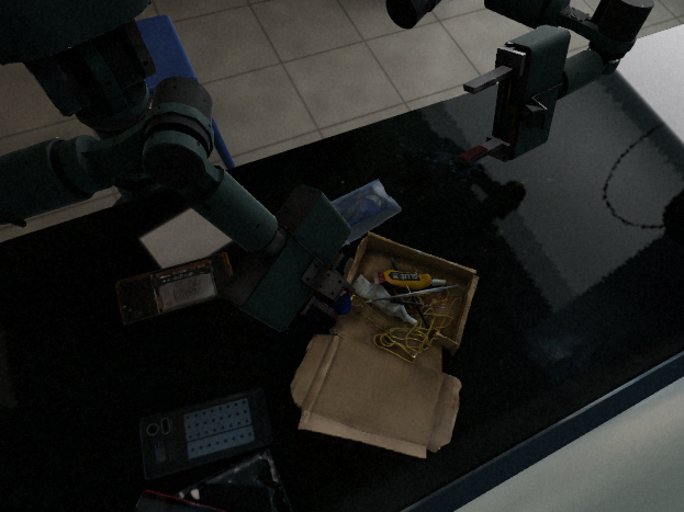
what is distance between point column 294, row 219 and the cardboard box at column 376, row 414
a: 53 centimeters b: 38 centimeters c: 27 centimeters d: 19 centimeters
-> c
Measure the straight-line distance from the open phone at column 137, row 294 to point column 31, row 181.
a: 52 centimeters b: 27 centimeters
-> b
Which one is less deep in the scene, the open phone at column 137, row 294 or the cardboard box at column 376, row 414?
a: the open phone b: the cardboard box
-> b
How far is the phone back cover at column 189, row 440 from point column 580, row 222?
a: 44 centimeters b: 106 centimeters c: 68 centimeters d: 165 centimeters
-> c
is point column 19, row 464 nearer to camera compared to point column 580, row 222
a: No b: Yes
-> b
